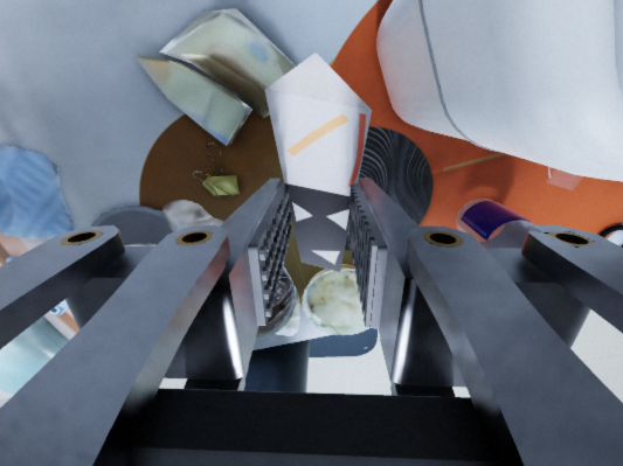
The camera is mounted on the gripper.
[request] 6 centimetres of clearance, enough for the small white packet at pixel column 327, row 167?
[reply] Yes.
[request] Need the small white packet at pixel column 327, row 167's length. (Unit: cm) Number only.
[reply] 6.3
